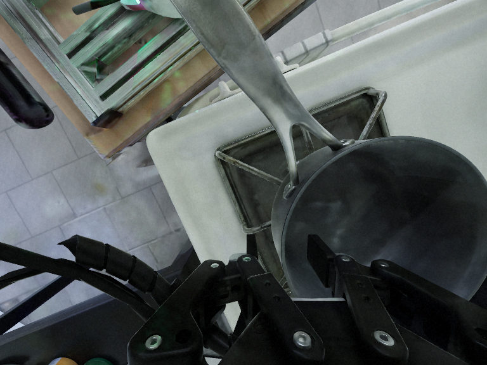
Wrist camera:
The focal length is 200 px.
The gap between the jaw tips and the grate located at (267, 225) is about 7.5 cm.
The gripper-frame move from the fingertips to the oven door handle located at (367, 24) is 19.7 cm right, 30.4 cm up and 24.6 cm forward.
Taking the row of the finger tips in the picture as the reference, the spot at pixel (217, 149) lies above it.
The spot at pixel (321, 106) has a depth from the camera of 25.0 cm.
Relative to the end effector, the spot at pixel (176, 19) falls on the left.
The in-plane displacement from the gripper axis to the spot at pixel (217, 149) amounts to 6.3 cm left and 7.8 cm up.
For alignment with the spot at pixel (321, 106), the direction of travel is right.
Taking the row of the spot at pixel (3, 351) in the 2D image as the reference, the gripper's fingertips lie above it.
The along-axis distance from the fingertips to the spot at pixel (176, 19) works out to 18.1 cm.
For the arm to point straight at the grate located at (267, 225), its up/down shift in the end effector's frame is 1.1 cm down.
